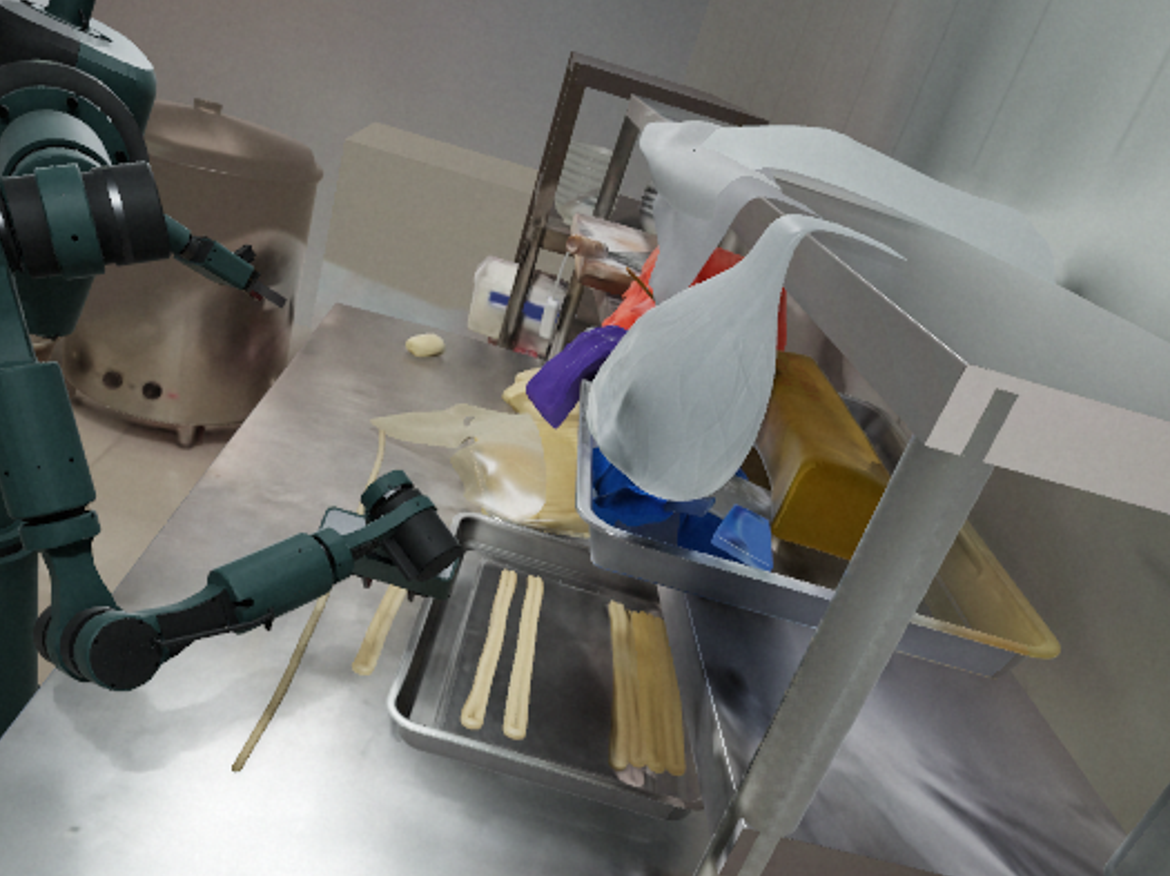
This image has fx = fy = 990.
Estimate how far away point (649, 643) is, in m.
1.279
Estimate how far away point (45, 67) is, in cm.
86.6
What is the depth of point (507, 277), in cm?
231.0
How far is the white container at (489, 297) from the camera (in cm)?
245.0
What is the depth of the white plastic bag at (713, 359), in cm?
67.5
